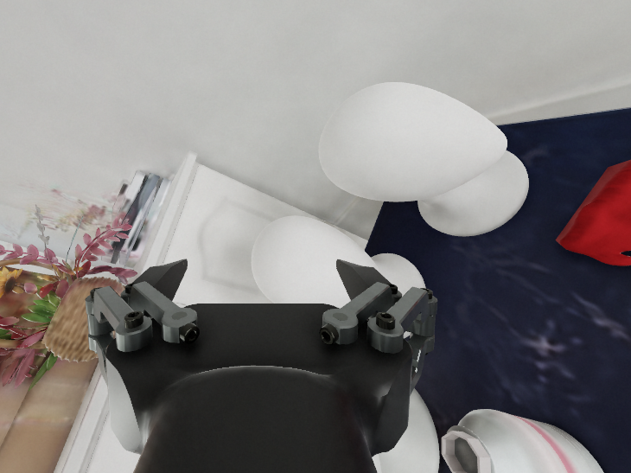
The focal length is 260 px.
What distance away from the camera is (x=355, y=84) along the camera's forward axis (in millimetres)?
508

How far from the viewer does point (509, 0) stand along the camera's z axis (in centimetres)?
39.5

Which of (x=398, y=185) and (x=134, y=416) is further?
(x=398, y=185)

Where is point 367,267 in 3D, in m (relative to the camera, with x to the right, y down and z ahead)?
(0.026, 0.014, 0.162)

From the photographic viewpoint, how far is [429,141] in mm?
325

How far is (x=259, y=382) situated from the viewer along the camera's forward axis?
2.12 inches

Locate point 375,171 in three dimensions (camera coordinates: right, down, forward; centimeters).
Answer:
(7.0, -8.9, 35.0)

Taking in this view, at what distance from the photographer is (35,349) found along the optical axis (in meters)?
0.48

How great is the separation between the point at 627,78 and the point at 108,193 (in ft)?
4.69

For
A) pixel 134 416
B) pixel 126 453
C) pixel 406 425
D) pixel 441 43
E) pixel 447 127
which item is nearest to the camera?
pixel 134 416

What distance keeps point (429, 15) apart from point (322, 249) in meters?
0.40

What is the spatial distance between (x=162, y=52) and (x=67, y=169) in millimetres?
706

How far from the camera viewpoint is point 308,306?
10.9cm

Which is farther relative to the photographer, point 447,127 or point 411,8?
point 411,8

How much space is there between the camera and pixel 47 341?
0.42 metres

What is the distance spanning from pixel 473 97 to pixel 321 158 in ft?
1.19

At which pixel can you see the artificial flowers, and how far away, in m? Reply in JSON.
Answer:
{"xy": [5, 278], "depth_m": 0.436}

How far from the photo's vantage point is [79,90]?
0.48m

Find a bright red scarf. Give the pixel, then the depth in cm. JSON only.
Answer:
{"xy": [616, 220], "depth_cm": 35.9}
